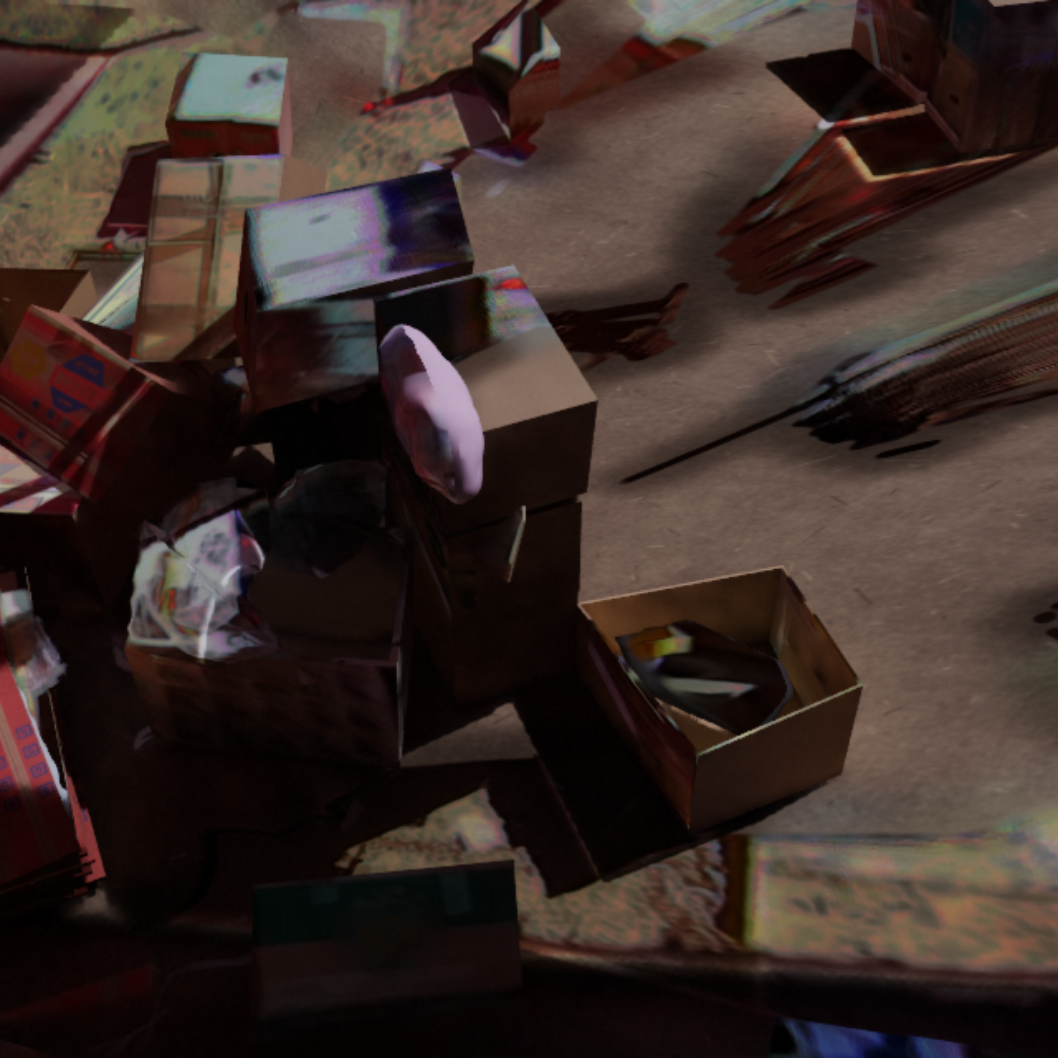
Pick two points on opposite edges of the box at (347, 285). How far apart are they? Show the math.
Physical span ≈ 47.7 cm
Endpoints: (234, 314), (472, 255)
Span in the image = √((472 − 234)² + (314 − 255)²) = 245 px
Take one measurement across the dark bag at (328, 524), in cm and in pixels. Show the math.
Physical span ≈ 22.8 cm
Endpoints: (328, 462), (328, 574)
Span in the image = 574 − 462 = 112 px
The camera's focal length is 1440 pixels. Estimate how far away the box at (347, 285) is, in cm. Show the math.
Depth = focal length × physical span ÷ span in the image = 1440 × 47.7 ÷ 245 = 280.4 cm
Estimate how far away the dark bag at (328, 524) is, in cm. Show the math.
Depth = focal length × physical span ÷ span in the image = 1440 × 22.8 ÷ 112 = 293.1 cm
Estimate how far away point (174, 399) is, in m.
2.827
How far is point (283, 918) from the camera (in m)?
2.259
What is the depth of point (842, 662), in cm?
275.0
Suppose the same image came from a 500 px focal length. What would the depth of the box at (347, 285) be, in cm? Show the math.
Depth = focal length × physical span ÷ span in the image = 500 × 47.7 ÷ 245 = 97.3 cm
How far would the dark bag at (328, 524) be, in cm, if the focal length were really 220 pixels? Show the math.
Depth = focal length × physical span ÷ span in the image = 220 × 22.8 ÷ 112 = 44.8 cm
